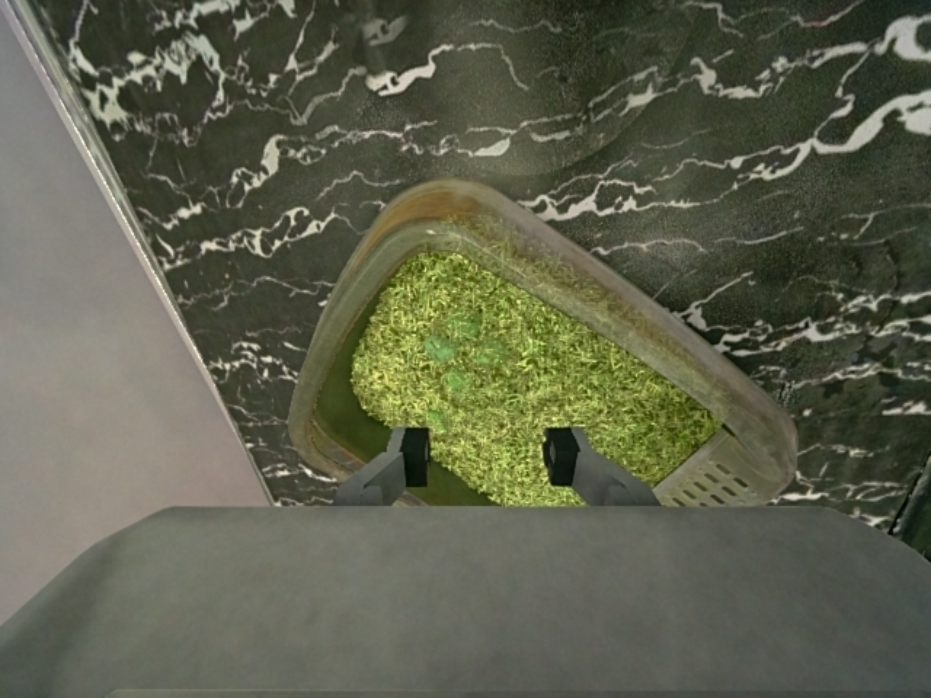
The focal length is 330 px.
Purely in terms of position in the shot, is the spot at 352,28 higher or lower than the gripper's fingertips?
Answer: higher
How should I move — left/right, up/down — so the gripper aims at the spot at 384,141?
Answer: left 73mm, then up 134mm
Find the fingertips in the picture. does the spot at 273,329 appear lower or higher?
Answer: higher
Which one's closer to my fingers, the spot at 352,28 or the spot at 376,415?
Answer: the spot at 376,415
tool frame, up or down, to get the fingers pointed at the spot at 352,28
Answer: up
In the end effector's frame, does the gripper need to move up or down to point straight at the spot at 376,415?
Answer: down
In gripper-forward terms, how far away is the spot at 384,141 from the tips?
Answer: about 192mm
